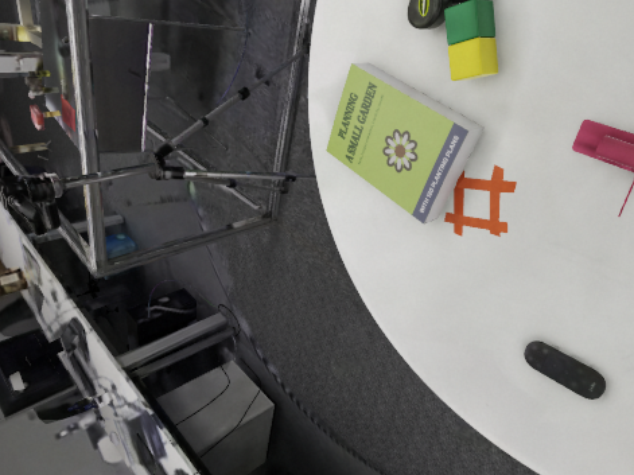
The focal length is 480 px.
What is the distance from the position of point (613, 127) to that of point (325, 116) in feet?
1.719

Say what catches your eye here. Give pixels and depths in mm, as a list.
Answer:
- yellow cube (475, 50): 674 mm
- green thick book (404, 135): 803 mm
- green cube (474, 12): 663 mm
- black oblong case (580, 374): 725 mm

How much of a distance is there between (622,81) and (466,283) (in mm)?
382

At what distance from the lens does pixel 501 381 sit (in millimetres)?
840

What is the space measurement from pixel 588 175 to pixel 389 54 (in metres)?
0.381

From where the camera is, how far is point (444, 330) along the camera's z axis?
901 millimetres

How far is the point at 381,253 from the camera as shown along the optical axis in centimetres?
96.8

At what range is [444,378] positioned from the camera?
3.054 feet

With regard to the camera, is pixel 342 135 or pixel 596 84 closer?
pixel 596 84

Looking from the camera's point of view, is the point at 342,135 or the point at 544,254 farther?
the point at 342,135

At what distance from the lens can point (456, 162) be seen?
758 mm

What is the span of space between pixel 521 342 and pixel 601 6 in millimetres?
497

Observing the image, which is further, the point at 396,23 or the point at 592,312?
the point at 396,23

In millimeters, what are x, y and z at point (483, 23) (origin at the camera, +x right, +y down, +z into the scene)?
(233, -297, 674)

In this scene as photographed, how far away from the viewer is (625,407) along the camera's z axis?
0.699 metres

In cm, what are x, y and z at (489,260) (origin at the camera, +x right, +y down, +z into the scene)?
(28.6, 3.8, 79.7)

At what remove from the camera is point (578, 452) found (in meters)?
0.769

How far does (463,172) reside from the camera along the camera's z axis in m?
0.791
